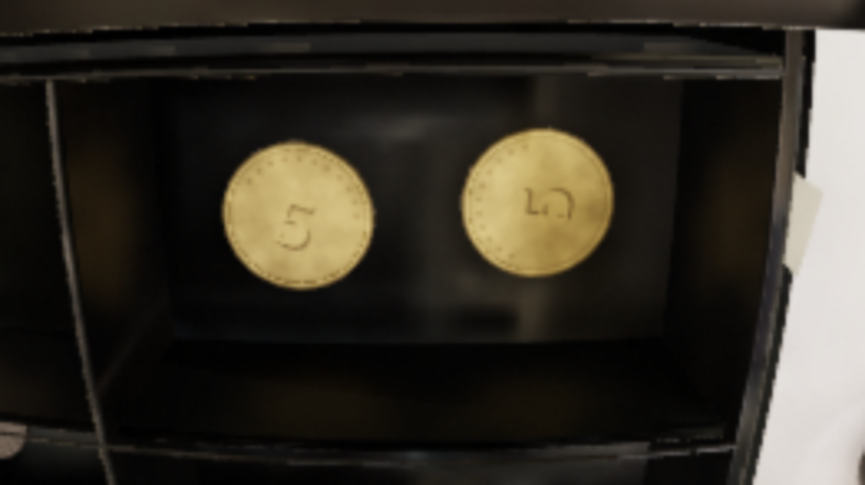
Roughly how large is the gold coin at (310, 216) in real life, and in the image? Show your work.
True span ≈ 2.7 cm
Edge pixels: (221, 216), (372, 216)
Span in pixels = 372 - 221 = 151 px
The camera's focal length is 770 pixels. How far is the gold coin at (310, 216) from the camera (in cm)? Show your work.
Distance = focal length * true span / span in pixels = 770 * 2.7 / 151 = 13.8 cm
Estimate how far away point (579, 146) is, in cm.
13.0
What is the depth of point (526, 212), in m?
0.13
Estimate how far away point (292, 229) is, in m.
0.13
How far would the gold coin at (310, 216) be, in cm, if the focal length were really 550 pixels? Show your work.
Distance = focal length * true span / span in pixels = 550 * 2.7 / 151 = 9.8 cm
